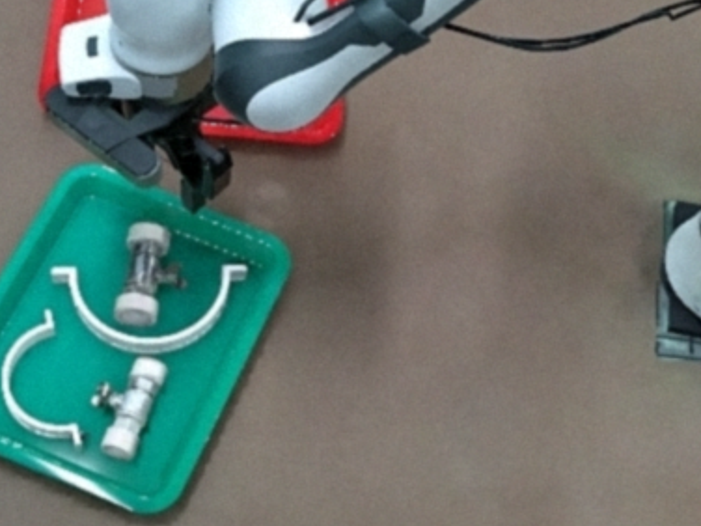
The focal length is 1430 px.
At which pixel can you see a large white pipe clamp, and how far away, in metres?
(142, 346), 1.474 metres

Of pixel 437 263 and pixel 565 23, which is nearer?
pixel 437 263

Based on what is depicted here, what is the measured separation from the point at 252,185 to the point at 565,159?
370mm

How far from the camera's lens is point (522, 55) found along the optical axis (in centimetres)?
173.8

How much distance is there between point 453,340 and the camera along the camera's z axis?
1542mm

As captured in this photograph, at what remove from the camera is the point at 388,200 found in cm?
161.6

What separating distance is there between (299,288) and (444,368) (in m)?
0.179

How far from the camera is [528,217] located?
1628 millimetres

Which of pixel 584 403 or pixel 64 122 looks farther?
pixel 584 403

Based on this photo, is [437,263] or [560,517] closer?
[560,517]

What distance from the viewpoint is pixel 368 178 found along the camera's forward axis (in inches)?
64.04

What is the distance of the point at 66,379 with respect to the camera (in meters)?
1.465

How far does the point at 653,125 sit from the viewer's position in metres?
1.711

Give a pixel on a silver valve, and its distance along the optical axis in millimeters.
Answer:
(131,303), 1466 millimeters

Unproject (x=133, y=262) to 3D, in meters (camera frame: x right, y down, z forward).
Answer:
(-0.225, -0.001, 1.499)

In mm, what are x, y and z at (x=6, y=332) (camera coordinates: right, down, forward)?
(-351, 71, 1481)

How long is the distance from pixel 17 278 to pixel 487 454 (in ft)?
1.694

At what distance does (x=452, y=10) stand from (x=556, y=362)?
1.835ft

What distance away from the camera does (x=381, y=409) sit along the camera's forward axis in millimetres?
1494
